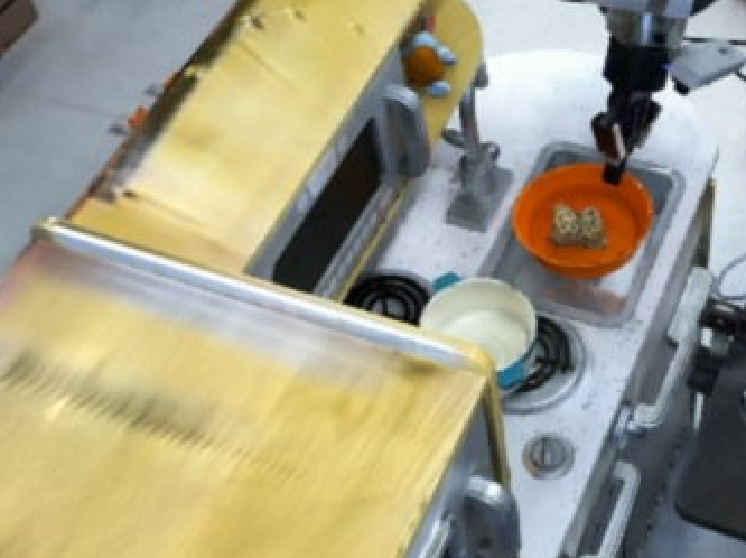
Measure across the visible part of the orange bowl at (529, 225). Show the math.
Physical span ≈ 15.7 cm
Edge pixels: (513, 221), (651, 221)
Span in pixels = 651 - 513 = 138 px
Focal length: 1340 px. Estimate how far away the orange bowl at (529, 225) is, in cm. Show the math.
Depth = focal length * physical span / span in pixels = 1340 * 15.7 / 138 = 152.4 cm
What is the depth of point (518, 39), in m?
2.67
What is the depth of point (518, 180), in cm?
164.6
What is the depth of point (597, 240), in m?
1.53
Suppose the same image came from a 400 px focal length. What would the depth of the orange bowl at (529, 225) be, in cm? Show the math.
Depth = focal length * physical span / span in pixels = 400 * 15.7 / 138 = 45.5 cm
